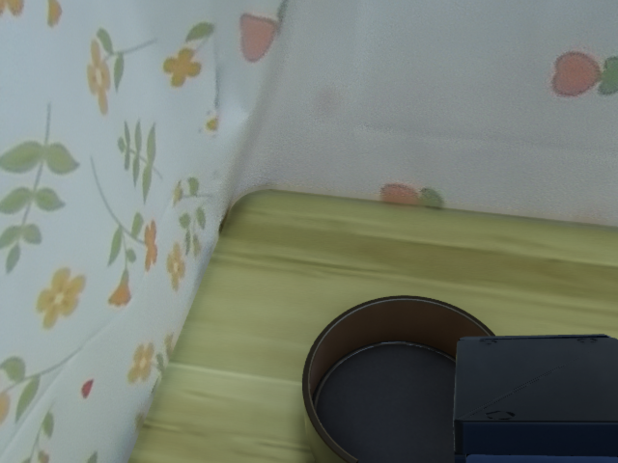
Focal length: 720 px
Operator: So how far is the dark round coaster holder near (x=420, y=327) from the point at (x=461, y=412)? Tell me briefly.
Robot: Somewhere around 32.9 centimeters.
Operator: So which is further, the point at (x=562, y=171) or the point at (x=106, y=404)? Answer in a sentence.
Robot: That's the point at (x=562, y=171).
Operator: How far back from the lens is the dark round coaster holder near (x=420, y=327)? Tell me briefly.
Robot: 46.1 centimeters.
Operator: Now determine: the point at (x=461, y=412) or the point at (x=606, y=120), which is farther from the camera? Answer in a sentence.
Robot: It would be the point at (x=606, y=120).
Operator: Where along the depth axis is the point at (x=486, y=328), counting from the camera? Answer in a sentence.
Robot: The depth is 42.5 centimeters.
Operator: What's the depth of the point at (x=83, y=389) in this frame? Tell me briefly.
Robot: Roughly 38.9 centimeters from the viewpoint.
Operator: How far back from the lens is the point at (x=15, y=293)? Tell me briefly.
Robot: Close to 31.1 centimeters.
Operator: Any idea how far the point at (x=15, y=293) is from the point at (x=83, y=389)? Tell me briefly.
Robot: 9.8 centimeters
